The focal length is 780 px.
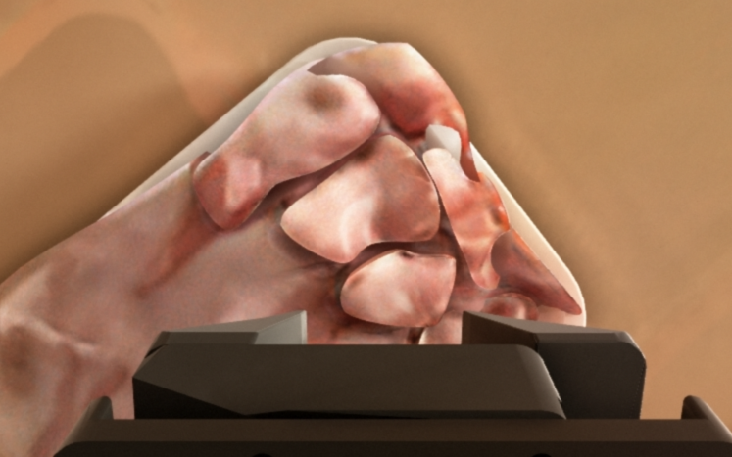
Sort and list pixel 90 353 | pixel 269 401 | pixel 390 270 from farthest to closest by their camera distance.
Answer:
pixel 90 353 > pixel 390 270 > pixel 269 401

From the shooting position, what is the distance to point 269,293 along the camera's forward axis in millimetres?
252

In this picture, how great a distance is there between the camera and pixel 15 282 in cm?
27.9

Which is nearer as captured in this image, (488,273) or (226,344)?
(226,344)

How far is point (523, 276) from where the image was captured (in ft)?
0.84

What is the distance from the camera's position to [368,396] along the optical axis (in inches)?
4.92

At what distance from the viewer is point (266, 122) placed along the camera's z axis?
25.4 cm

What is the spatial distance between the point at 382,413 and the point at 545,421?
2.4 cm

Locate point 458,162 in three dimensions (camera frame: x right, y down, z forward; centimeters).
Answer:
(3.0, -2.2, 25.6)

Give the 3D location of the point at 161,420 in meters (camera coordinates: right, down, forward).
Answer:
(-0.030, 0.029, 0.116)

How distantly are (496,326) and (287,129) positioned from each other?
113mm

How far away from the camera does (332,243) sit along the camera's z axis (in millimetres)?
241

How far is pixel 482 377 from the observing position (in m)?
0.13

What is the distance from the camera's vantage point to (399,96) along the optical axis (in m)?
0.25

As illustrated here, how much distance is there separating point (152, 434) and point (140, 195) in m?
0.17

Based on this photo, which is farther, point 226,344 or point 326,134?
point 326,134

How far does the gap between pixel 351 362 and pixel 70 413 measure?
187mm

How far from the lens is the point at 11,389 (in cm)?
28.7

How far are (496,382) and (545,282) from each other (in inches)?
5.32

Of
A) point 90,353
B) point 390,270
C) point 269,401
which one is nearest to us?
point 269,401

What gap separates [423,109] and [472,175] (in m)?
0.03

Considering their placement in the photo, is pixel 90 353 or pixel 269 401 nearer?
pixel 269 401

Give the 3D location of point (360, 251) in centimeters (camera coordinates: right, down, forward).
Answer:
(-0.2, 0.7, 24.7)
